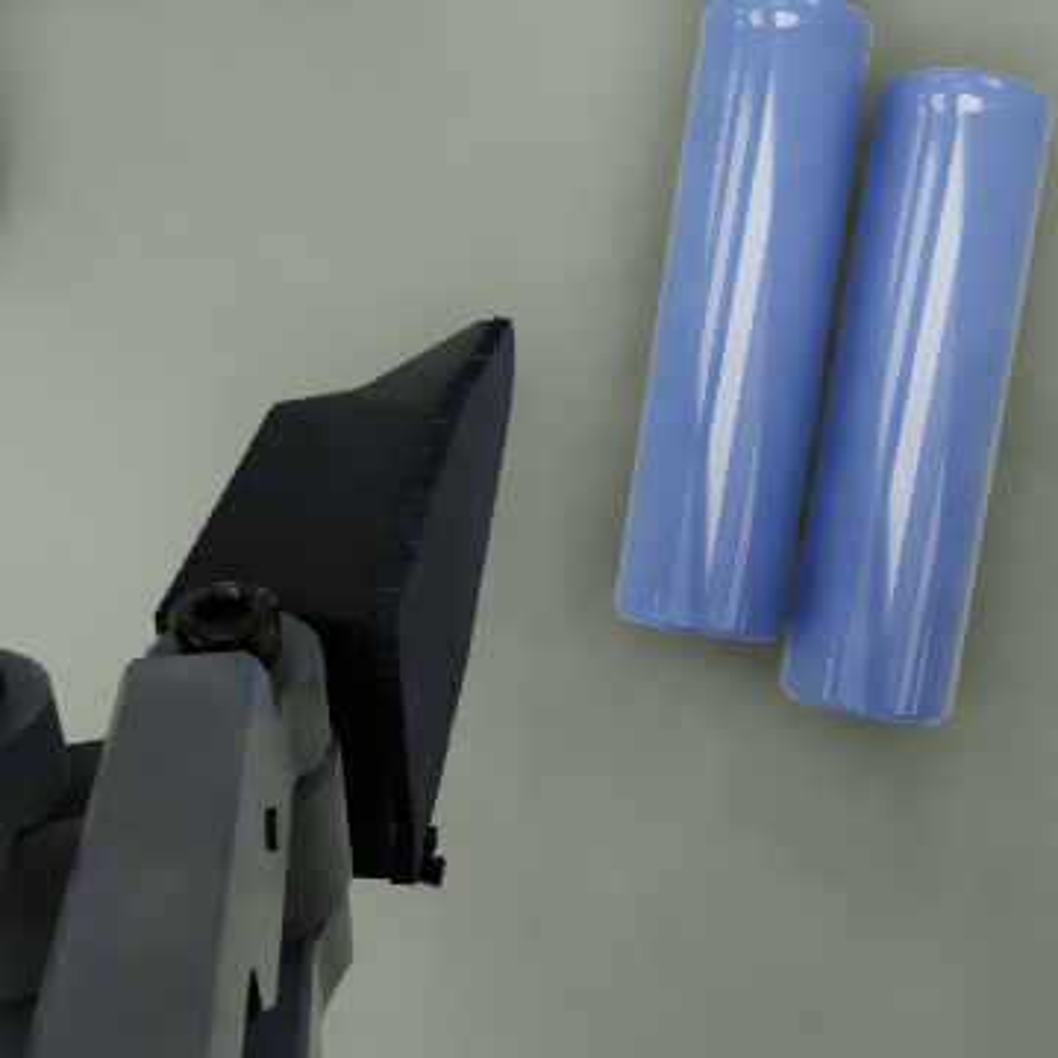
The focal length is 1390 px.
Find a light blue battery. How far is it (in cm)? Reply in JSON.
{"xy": [765, 127], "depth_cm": 13.8}
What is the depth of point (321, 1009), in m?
0.08
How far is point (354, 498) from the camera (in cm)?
8.7
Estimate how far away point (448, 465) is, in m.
0.09
